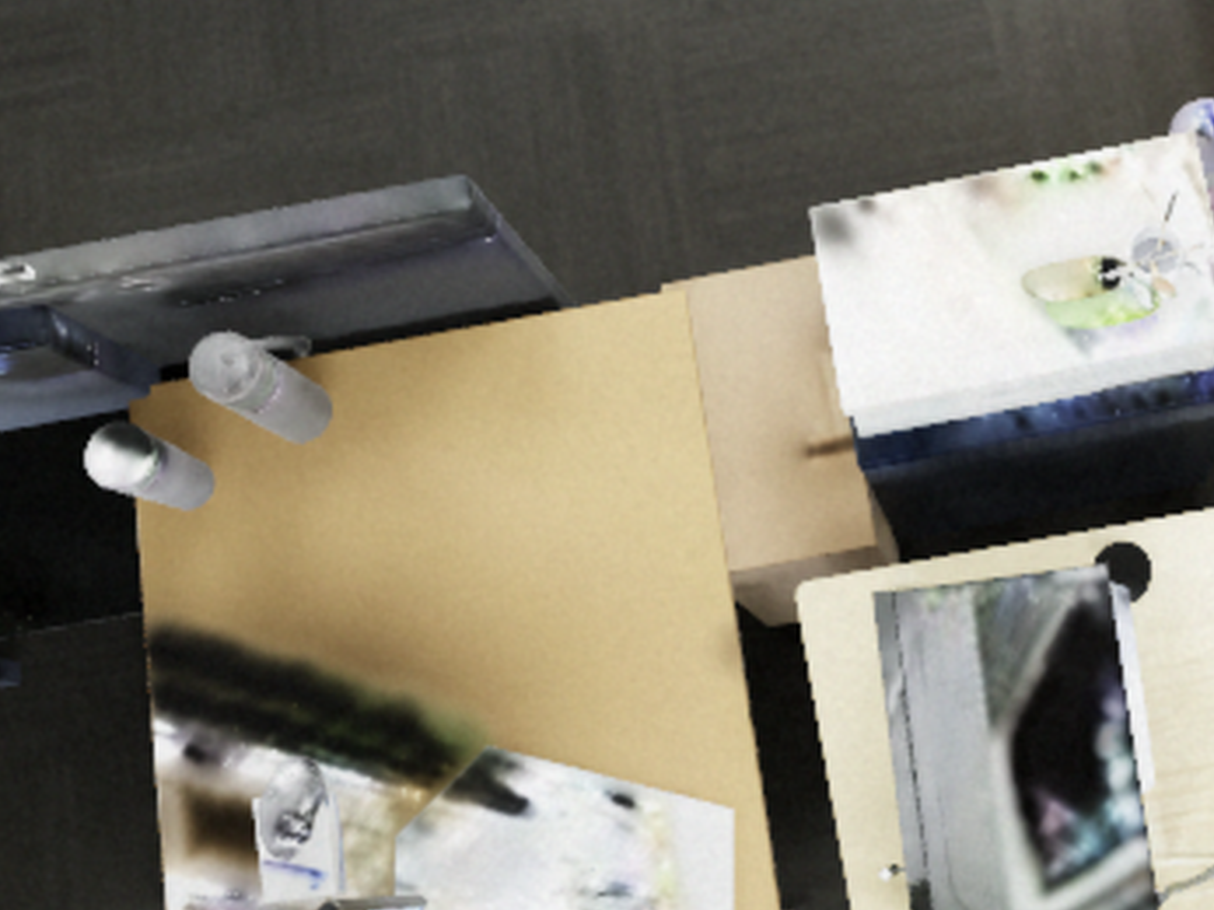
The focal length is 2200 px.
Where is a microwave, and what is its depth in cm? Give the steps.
Position in the image: (1012, 799)
Opposite edges: (892, 772), (1150, 740)
Size in pixels = √((1150 - 892)² + (772 - 740)²) = 260 px
Real size ≈ 32.3 cm
Distance = focal length · real size / size in pixels = 2200 · 32.3 / 260 = 273.3 cm
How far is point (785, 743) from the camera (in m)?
3.81
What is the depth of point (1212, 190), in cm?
358.4
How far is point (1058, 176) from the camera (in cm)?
297.5
